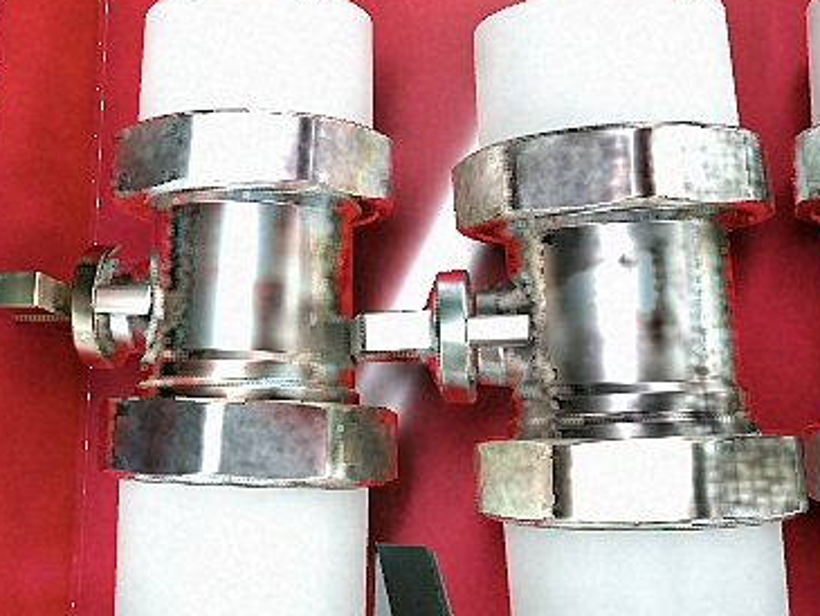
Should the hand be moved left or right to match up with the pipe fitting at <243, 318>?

Hmm, right.

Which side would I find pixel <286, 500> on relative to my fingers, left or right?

That's right.

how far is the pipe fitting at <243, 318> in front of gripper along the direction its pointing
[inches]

Around 1.7 inches to go.

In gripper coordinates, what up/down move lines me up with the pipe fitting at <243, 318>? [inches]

It's 1.0 inches up.

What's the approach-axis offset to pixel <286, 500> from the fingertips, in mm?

33 millimetres in the pointing direction.

